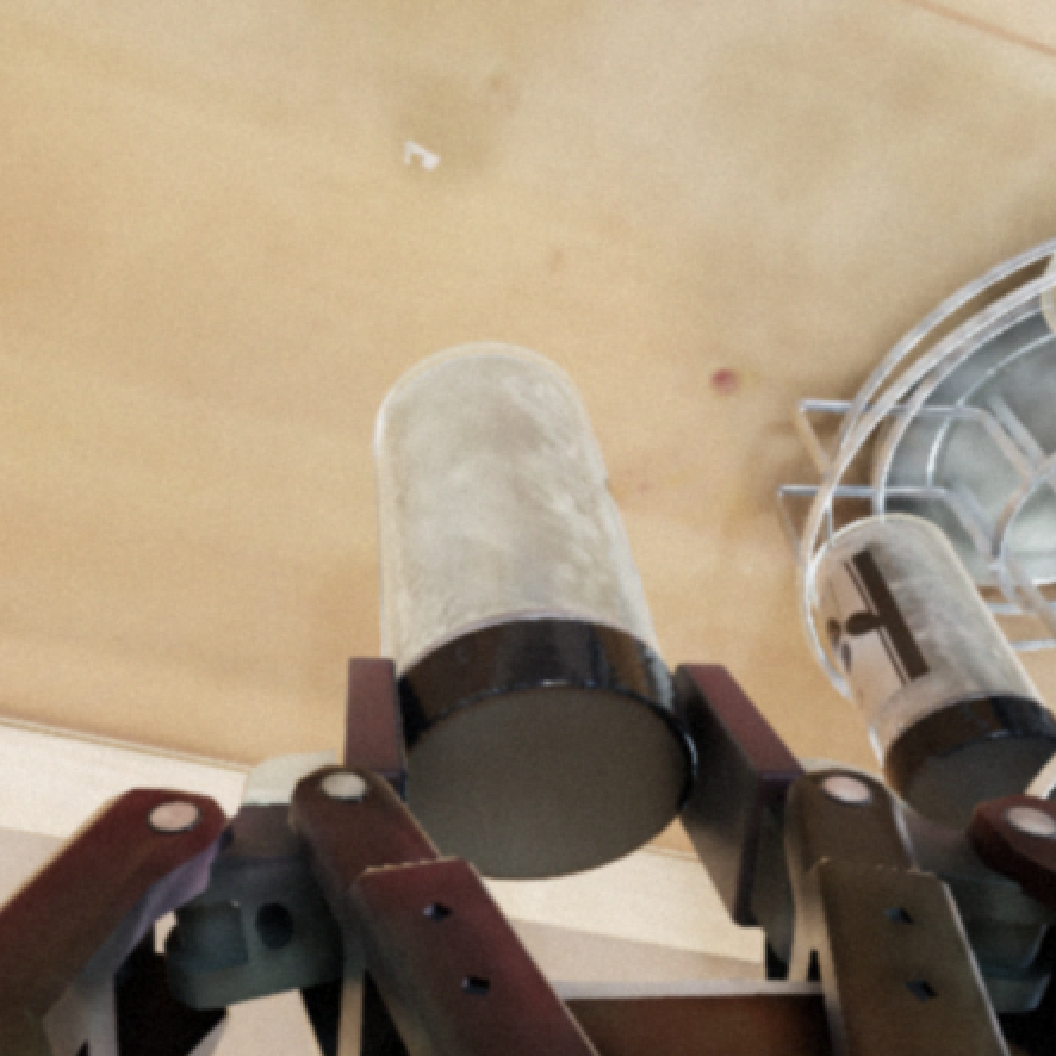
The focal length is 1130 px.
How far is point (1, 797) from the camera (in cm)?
38.9
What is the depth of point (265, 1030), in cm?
36.1
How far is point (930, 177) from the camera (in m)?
0.293
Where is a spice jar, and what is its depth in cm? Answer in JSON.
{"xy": [489, 551], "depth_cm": 16.7}
